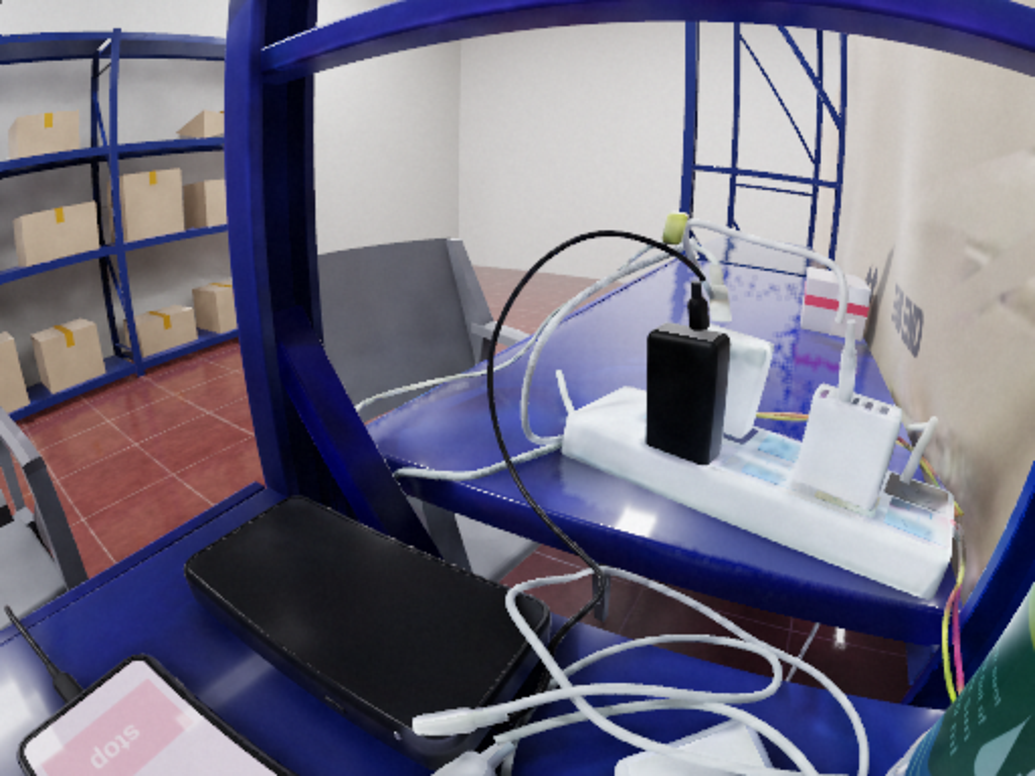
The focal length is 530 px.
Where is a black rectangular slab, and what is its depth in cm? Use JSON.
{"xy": [366, 663], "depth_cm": 14.8}
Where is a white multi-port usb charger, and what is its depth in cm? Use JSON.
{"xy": [852, 459], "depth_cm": 20.6}
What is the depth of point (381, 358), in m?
0.964
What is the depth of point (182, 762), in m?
0.109
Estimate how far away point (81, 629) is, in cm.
15.5
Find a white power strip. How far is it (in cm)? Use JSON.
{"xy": [825, 532], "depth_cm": 21.5}
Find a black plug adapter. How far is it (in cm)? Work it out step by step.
Position in the image: (678, 427)
Opposite edges: (646, 372), (727, 374)
Size in pixels = √((727 − 646)² + (374 − 372)²) = 81 px
Physical size ≈ 4.0 cm
Depth = focal length × physical size / size in pixels = 530 × 4.0 / 81 = 26.2 cm
